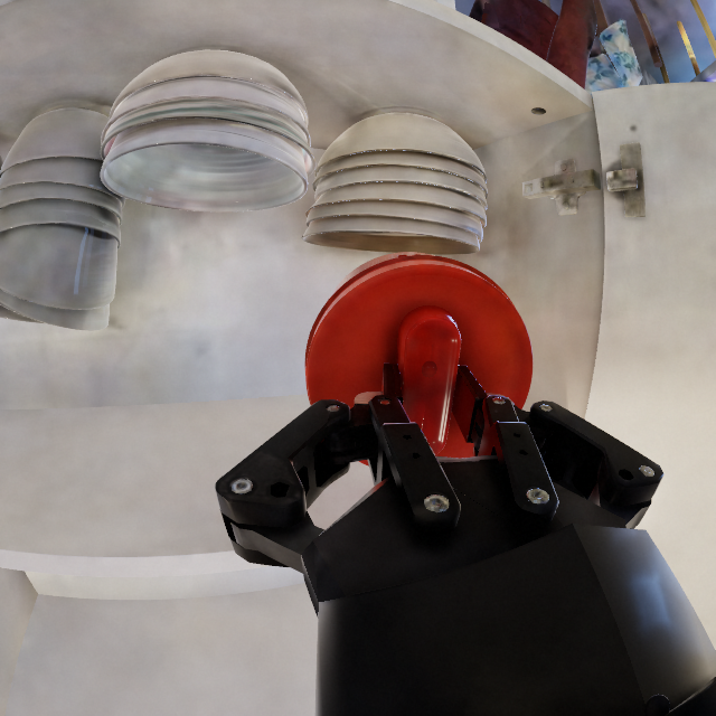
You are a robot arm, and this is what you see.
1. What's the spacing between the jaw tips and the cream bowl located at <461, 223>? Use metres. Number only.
0.171
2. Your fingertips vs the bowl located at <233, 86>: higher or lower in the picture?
lower
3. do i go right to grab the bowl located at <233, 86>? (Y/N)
N
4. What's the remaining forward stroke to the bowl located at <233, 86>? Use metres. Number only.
0.054
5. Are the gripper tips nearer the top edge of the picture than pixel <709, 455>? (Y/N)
Y
